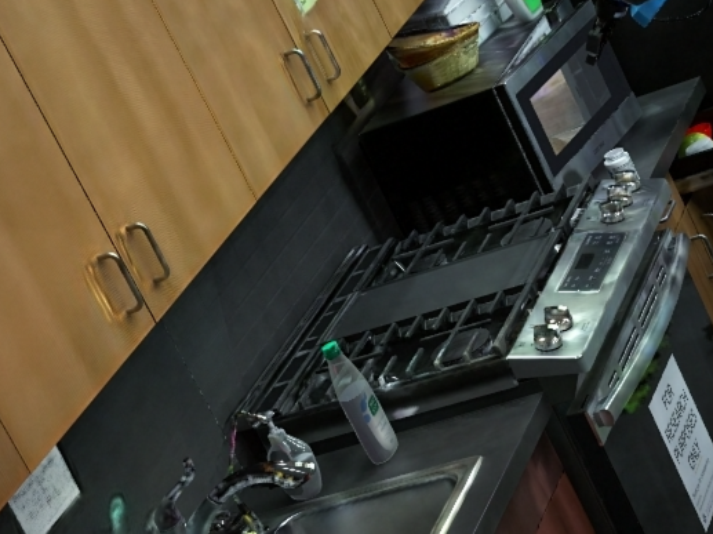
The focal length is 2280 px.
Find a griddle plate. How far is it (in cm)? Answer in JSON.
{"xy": [458, 280], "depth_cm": 437.7}
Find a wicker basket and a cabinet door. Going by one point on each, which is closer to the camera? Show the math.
Wicker basket: pixel (415, 40), depth: about 497.5 cm
Cabinet door: pixel (40, 236), depth: about 337.7 cm
Compare the depths: 337.7 < 497.5
Closer: cabinet door
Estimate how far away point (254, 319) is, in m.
4.42
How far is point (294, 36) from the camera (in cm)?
425.4
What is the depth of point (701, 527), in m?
4.26
